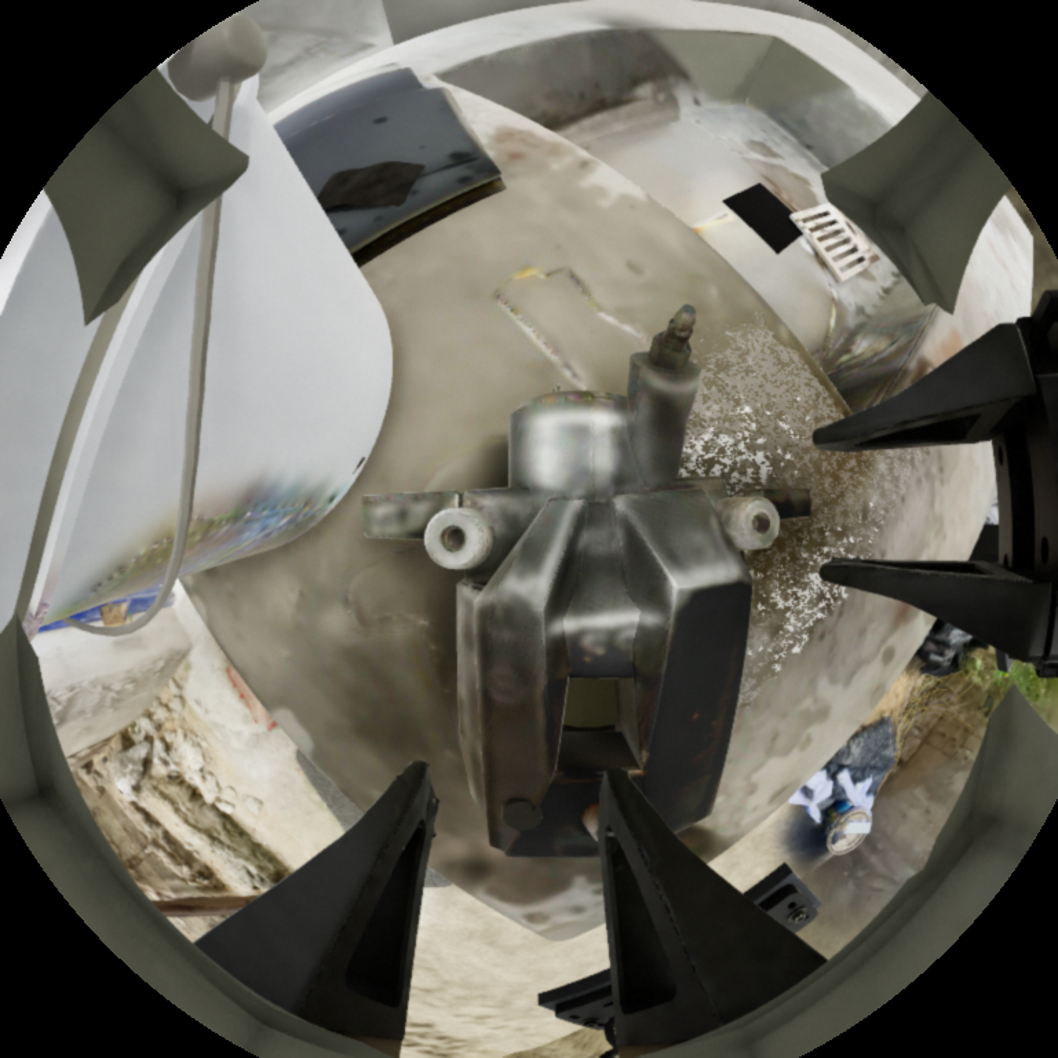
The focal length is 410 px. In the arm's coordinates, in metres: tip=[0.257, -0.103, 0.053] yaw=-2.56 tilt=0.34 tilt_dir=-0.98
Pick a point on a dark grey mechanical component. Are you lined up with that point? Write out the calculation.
Dark grey mechanical component: at (555, 579)
Where the gripper would land: (517, 758)
Error right in the image ≈ 0.008 m
Error up in the image ≈ 0.050 m
Image right, in the arm's axes = (cos(yaw), sin(yaw)) = (cos(-2.56), sin(-2.56)) = (-0.836, -0.549)
Image up, in the arm's axes = (-sin(yaw), cos(yaw)) = (0.549, -0.836)
Move = error right × image right + error up × image up = 0.008 × (-0.836, -0.549) + 0.050 × (0.549, -0.836) = (0.021, -0.046) m
New position = tip + move = (0.257, -0.103) + (0.021, -0.046) = (0.278, -0.149) m
Distance to move = √(0.021² + (-0.046)²) = 0.051 m
Lined up (within 0.02 m)? 0.051 ≥ 0.02, so no
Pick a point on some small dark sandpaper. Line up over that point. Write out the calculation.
Small dark sandpaper: at (364, 181)
Where the gripper would land: (517, 758)
Error right in the image ≈ -0.095 m
Error up in the image ≈ 0.252 m
Image right, in the arm's axes = (cos(yaw), sin(yaw)) = (cos(-2.56), sin(-2.56)) = (-0.836, -0.549)
Image up, in the arm's axes = (-sin(yaw), cos(yaw)) = (0.549, -0.836)
Move = error right × image right + error up × image up = -0.095 × (-0.836, -0.549) + 0.252 × (0.549, -0.836) = (0.218, -0.159) m
New position = tip + move = (0.257, -0.103) + (0.218, -0.159) = (0.475, -0.262) m
Distance to move = √(0.218² + (-0.159)²) = 0.270 m
Lined up before moving (within 0.02 m)? 0.270 ≥ 0.02, so no
